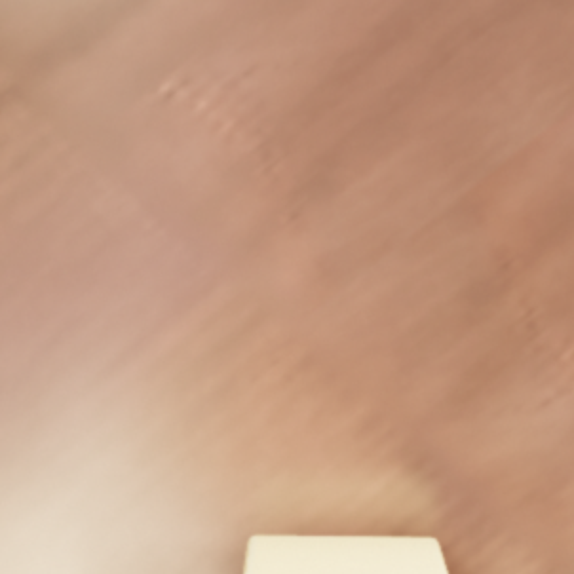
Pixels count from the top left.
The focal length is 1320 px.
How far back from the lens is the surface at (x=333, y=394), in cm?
I'd estimate 19.0cm.
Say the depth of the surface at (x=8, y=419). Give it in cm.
About 19.2cm from the camera.
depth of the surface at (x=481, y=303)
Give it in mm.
Around 187mm.
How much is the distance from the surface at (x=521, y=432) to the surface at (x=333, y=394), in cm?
roughly 2.8cm
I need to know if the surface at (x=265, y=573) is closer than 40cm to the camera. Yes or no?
Yes
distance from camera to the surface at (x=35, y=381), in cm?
19.1cm.
